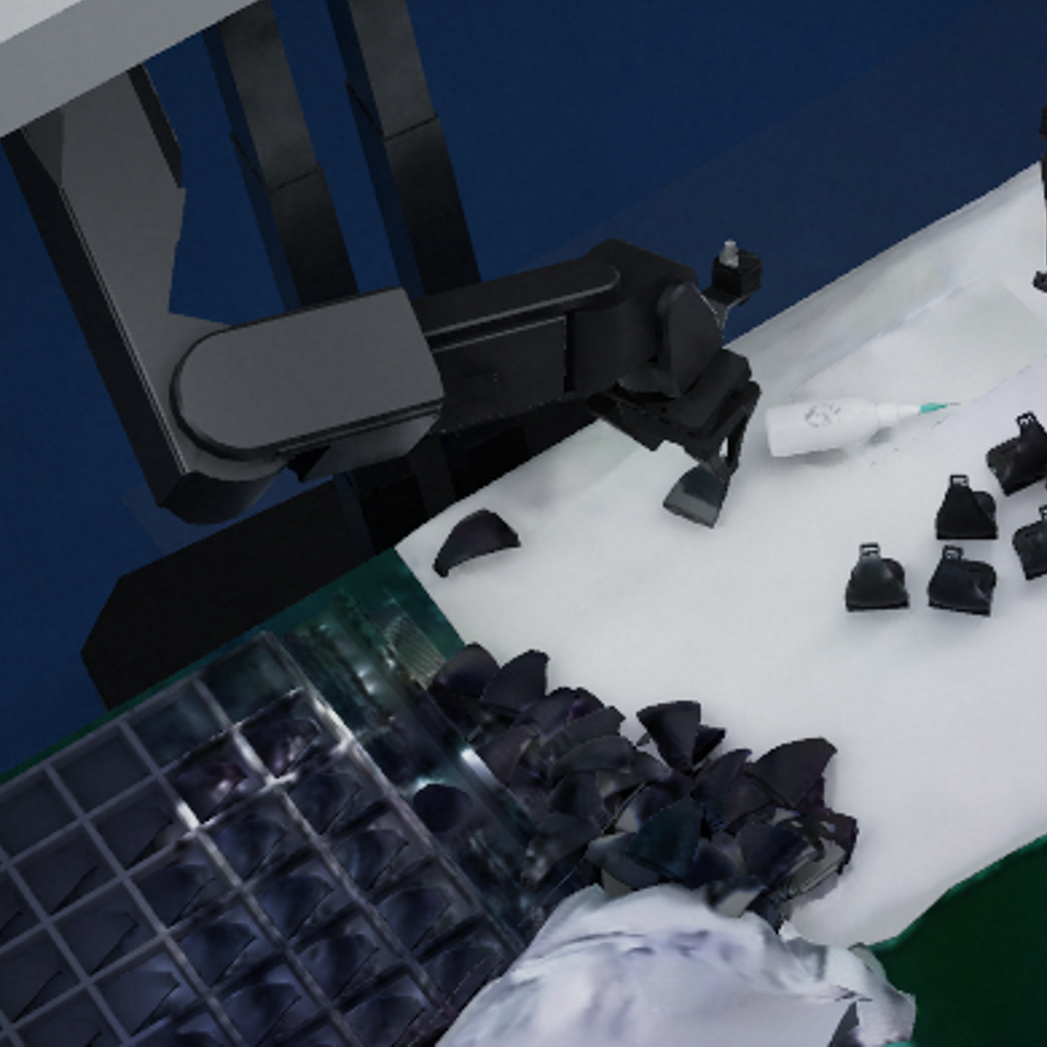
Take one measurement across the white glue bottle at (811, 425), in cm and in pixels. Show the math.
True span: about 7.7 cm
Endpoints: (767, 432), (877, 416)
Span in the image = sqrt((877 - 767)^2 + (432 - 416)^2) = 111 px
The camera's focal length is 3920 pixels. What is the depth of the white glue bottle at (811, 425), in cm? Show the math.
Distance from the camera = focal length * true span / span in the image = 3920 * 7.7 / 111 = 271.9 cm
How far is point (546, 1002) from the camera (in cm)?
237.5
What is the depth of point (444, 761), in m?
2.61
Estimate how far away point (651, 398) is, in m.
2.59
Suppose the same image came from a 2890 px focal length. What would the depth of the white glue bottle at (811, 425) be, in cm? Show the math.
Distance from the camera = focal length * true span / span in the image = 2890 * 7.7 / 111 = 200.5 cm
